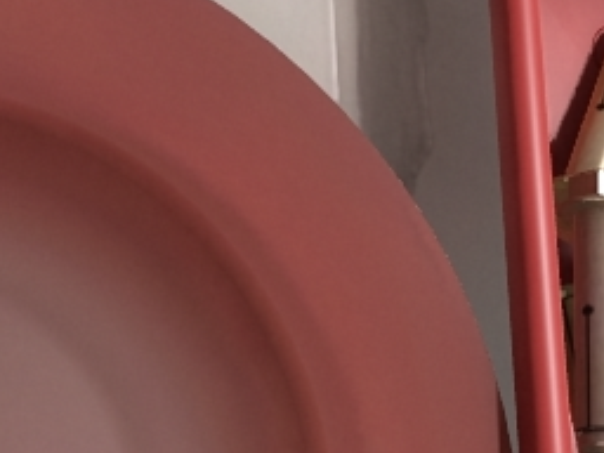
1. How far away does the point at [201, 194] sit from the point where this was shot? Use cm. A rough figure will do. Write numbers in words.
Thirty-three centimetres.
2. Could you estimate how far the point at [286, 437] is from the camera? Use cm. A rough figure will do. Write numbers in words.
Thirty-three centimetres.
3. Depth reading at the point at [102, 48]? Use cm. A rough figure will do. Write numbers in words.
Thirty-three centimetres.
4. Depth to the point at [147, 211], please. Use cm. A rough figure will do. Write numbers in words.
Thirty-three centimetres.
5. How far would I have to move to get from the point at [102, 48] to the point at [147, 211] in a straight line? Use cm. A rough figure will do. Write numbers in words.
Three centimetres.
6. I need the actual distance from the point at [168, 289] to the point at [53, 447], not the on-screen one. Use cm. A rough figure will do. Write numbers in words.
Four centimetres.
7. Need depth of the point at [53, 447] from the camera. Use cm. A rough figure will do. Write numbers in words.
Thirty-three centimetres.
